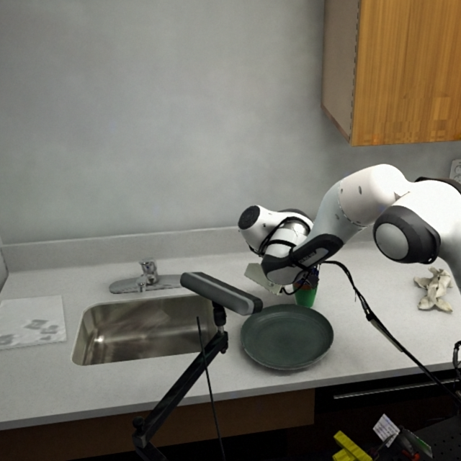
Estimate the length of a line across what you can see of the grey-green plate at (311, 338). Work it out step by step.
Actual span: about 24.9 cm
Edges: (240, 336), (333, 336)
Span in the image = 333 - 240 = 93 px
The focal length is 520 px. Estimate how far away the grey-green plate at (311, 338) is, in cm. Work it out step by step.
Depth = focal length * actual span / span in the image = 520 * 24.9 / 93 = 139.2 cm
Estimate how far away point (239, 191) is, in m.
1.71
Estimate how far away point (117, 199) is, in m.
1.65
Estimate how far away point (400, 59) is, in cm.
124.3
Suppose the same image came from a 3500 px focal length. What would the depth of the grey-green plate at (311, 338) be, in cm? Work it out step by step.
Depth = focal length * actual span / span in the image = 3500 * 24.9 / 93 = 937.1 cm
